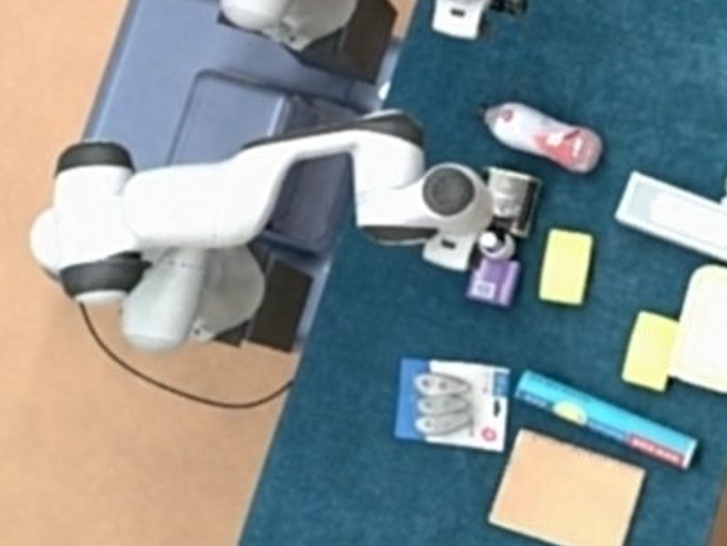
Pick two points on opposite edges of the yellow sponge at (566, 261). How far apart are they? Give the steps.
Actual span ≈ 11.0 cm
Opposite edges: (559, 301), (571, 233)
Span in pixels = √((571 - 559)² + (301 - 233)²) = 69 px
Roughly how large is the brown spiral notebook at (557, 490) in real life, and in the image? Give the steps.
Actual span ≈ 21.2 cm
Opposite edges: (504, 473), (631, 515)
Span in pixels = √((631 - 504)² + (515 - 473)²) = 134 px
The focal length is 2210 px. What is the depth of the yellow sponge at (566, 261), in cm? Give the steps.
Distance = focal length × actual span / span in pixels = 2210 × 11.0 / 69 = 352.3 cm
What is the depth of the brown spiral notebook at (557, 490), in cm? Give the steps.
Distance = focal length × actual span / span in pixels = 2210 × 21.2 / 134 = 349.6 cm
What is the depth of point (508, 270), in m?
3.525
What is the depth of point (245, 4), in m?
3.275
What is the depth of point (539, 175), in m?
3.602
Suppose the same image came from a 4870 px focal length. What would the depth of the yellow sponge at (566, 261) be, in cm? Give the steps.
Distance = focal length × actual span / span in pixels = 4870 × 11.0 / 69 = 776.4 cm
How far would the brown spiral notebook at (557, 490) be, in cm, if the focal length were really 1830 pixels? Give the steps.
Distance = focal length × actual span / span in pixels = 1830 × 21.2 / 134 = 289.5 cm
